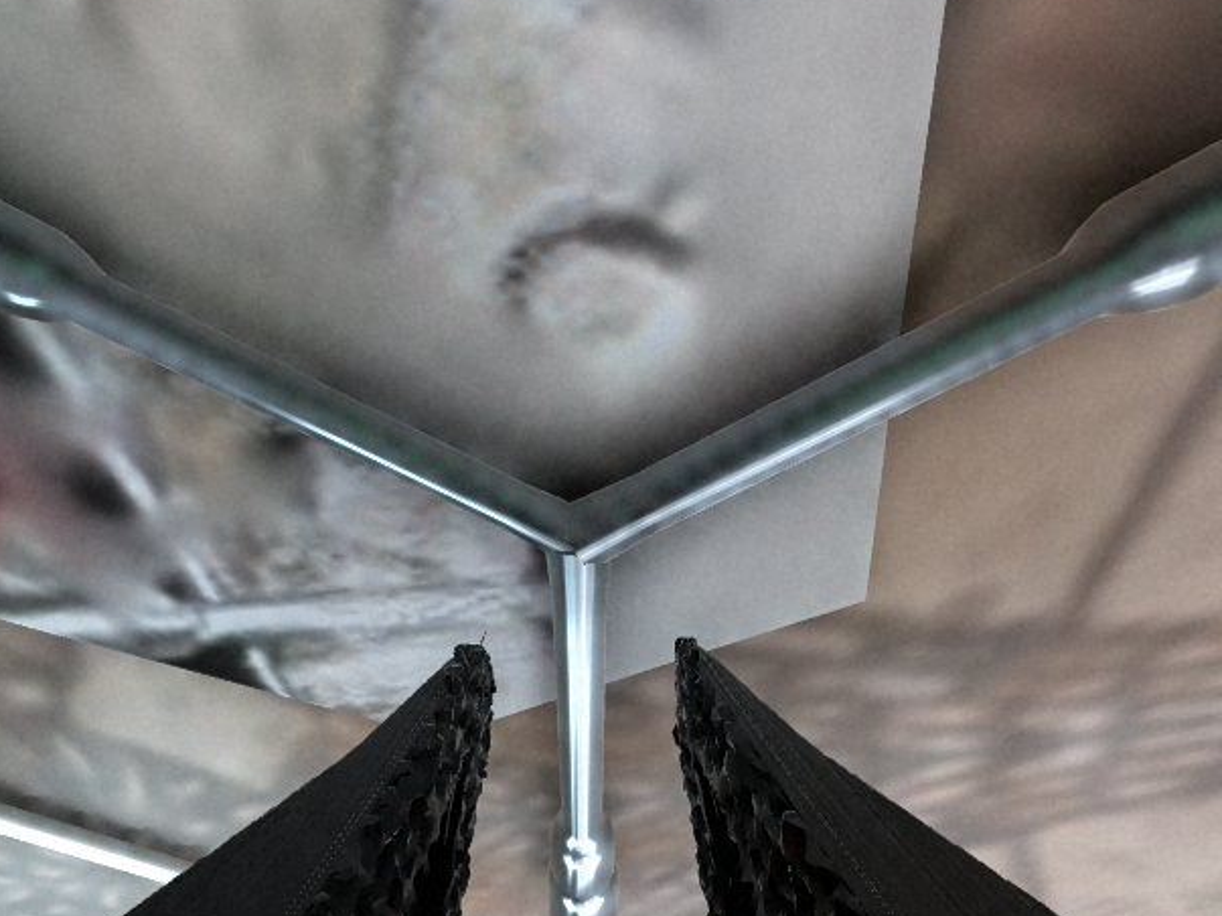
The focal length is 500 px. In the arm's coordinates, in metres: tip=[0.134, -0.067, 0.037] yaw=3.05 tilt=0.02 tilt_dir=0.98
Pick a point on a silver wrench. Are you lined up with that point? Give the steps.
Silver wrench: at (33, 825)
Going straight down, the gripper lands at: (581, 642)
Error right in the image ≈ -0.168 m
Error up in the image ≈ -0.083 m
Image right, in the arm's axes = (cos(yaw), sin(yaw)) = (cos(3.05), sin(3.05)) = (-0.996, 0.091)
Image up, in the arm's axes = (-sin(yaw), cos(yaw)) = (-0.091, -0.996)
Move = error right × image right + error up × image up = -0.168 × (-0.996, 0.091) + (-0.083) × (-0.091, -0.996) = (0.175, 0.067) m
Target = tip + move = (0.134, -0.067) + (0.175, 0.067) = (0.309, 0.000) m
Distance to move = √(0.175² + 0.067²) = 0.187 m
Lined up (within 0.02 m)? 0.187 ≥ 0.02, so no
